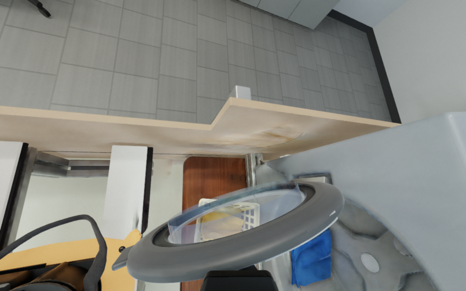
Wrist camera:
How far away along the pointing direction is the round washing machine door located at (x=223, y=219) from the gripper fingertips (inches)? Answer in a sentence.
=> The round washing machine door located at (x=223, y=219) lies ahead of the gripper tips, along the gripper axis, by 0.4 in.
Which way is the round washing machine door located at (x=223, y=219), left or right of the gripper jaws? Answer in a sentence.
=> To reach the round washing machine door located at (x=223, y=219), the hand has to go left.
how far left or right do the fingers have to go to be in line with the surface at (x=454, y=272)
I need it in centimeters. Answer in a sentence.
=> The sideways correction needed to align the end effector with the surface at (x=454, y=272) is 17.4 cm right.
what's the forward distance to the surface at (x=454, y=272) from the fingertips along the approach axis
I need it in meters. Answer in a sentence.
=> Measured along the approach axis, the fingertips are short of the surface at (x=454, y=272) by 0.007 m.
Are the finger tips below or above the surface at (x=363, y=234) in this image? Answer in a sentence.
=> In the image, the finger tips are below the surface at (x=363, y=234).
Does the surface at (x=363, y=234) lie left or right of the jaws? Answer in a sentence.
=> With respect to the fingers, the surface at (x=363, y=234) is located on the right.
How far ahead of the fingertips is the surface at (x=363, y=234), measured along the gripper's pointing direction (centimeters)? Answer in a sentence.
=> The approach-axis offset between the TCP and the surface at (x=363, y=234) is 18.7 cm.
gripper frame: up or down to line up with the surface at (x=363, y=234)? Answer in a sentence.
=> In the gripper's frame, the vertical direction toward the surface at (x=363, y=234) is down.
